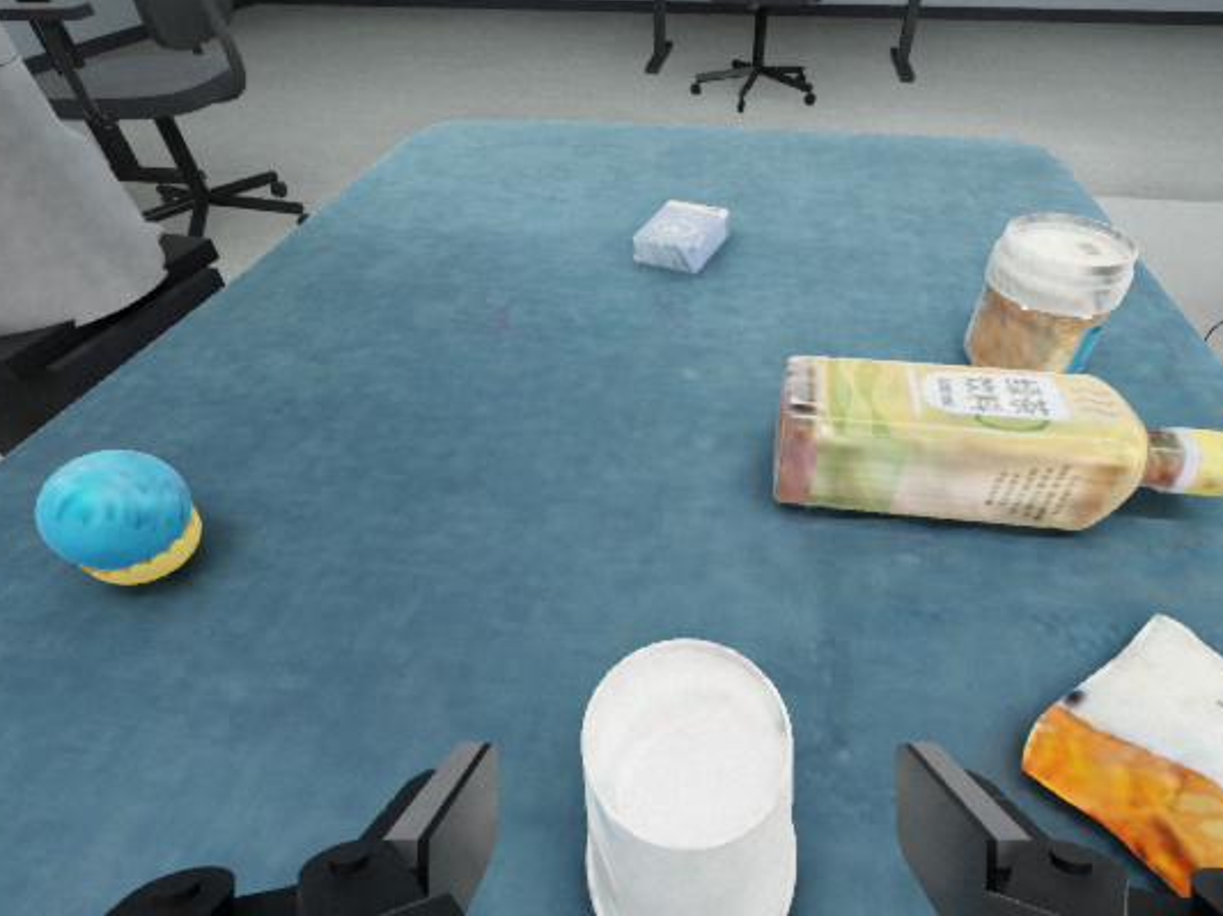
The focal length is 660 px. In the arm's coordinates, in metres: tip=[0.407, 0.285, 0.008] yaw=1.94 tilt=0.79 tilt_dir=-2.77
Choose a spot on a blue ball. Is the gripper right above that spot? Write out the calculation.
Blue ball: at (97, 529)
Going straight down, the gripper lands at: (693, 826)
Offset right in the image ≈ -0.233 m
Offset up in the image ≈ 0.120 m
Image right, in the arm's axes = (cos(yaw), sin(yaw)) = (cos(1.94), sin(1.94)) = (-0.361, 0.933)
Image up, in the arm's axes = (-sin(yaw), cos(yaw)) = (-0.933, -0.361)
Move = offset right * image right + offset up * image up = -0.233 * (-0.361, 0.933) + 0.120 * (-0.933, -0.361) = (-0.028, -0.261) m
New position = tip + move = (0.407, 0.285) + (-0.028, -0.261) = (0.379, 0.024) m
Distance to move = sqrt((-0.028)^2 + (-0.261)^2) = 0.262 m
Lined up (within 0.02 m)? 0.262 >= 0.02, so no
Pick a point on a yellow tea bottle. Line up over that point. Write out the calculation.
Yellow tea bottle: at (912, 455)
Going straight down, the gripper lands at: (693, 826)
Offset right in the image ≈ 0.101 m
Offset up in the image ≈ 0.158 m
Image right, in the arm's axes = (cos(yaw), sin(yaw)) = (cos(1.94), sin(1.94)) = (-0.361, 0.933)
Image up, in the arm's axes = (-sin(yaw), cos(yaw)) = (-0.933, -0.361)
Move = offset right * image right + offset up * image up = 0.101 * (-0.361, 0.933) + 0.158 * (-0.933, -0.361) = (-0.184, 0.037) m
New position = tip + move = (0.407, 0.285) + (-0.184, 0.037) = (0.223, 0.322) m
Distance to move = sqrt((-0.184)^2 + 0.037^2) = 0.188 m
Lined up already (within 0.02 m)? 0.188 >= 0.02, so no
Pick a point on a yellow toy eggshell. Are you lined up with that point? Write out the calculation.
Yellow toy eggshell: at (157, 570)
Going straight down, the gripper lands at: (693, 826)
Offset right in the image ≈ -0.229 m
Offset up in the image ≈ 0.124 m
Image right, in the arm's axes = (cos(yaw), sin(yaw)) = (cos(1.94), sin(1.94)) = (-0.361, 0.933)
Image up, in the arm's axes = (-sin(yaw), cos(yaw)) = (-0.933, -0.361)
Move = offset right * image right + offset up * image up = -0.229 * (-0.361, 0.933) + 0.124 * (-0.933, -0.361) = (-0.033, -0.258) m
New position = tip + move = (0.407, 0.285) + (-0.033, -0.258) = (0.374, 0.027) m
Distance to move = sqrt((-0.033)^2 + (-0.258)^2) = 0.260 m
Lined up (within 0.02 m)? 0.260 >= 0.02, so no
